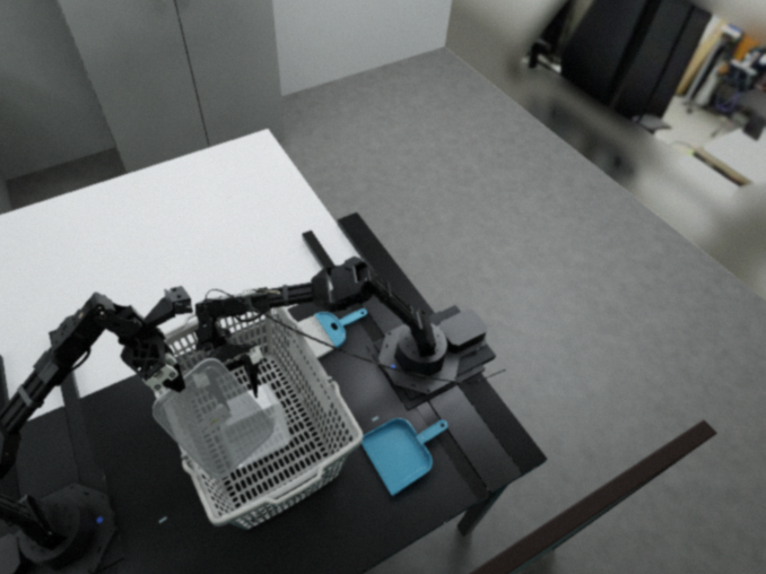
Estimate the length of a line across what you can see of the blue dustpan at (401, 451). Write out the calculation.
Actual span ≈ 19.9 cm
Edge pixels: (375, 467), (447, 425)
Span in pixels = √((447 − 375)² + (467 − 425)²) = 83 px
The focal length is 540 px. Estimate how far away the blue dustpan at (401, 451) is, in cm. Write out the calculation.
Depth = focal length × actual span ÷ span in pixels = 540 × 19.9 ÷ 83 = 129.5 cm
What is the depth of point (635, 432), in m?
2.07
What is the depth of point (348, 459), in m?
1.29
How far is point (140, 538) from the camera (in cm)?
118.4
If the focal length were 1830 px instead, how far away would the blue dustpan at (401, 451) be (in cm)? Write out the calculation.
Depth = focal length × actual span ÷ span in pixels = 1830 × 19.9 ÷ 83 = 438.8 cm
